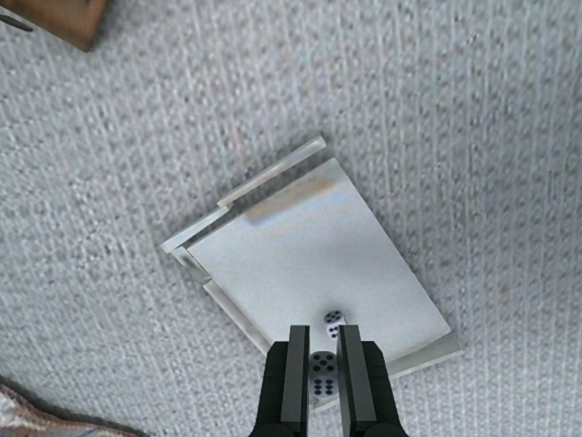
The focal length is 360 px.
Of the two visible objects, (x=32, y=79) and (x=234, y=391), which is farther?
(x=234, y=391)

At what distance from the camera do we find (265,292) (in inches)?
7.80

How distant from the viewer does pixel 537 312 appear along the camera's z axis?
0.198 metres

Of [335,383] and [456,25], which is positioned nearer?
[335,383]

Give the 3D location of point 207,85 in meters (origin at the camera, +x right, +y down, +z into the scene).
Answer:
(-0.038, -0.061, 0.167)

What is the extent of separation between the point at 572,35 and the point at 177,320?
9.67 inches

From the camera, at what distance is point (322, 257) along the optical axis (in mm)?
190

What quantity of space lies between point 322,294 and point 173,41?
144 mm

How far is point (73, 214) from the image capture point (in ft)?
0.643

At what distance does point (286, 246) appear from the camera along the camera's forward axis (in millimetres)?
188

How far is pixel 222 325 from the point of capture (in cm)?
21.5

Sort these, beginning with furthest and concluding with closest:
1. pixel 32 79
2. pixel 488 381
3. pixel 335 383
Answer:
pixel 488 381
pixel 32 79
pixel 335 383

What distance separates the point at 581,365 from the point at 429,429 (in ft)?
0.339

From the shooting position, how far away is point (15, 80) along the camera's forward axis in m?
0.173

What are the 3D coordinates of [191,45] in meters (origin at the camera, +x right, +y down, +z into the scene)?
(-0.044, -0.077, 0.162)

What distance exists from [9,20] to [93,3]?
0.051 m

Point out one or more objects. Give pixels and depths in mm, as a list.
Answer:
- white plastic tray (276, 273): 194 mm

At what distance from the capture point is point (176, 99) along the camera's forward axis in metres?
0.171
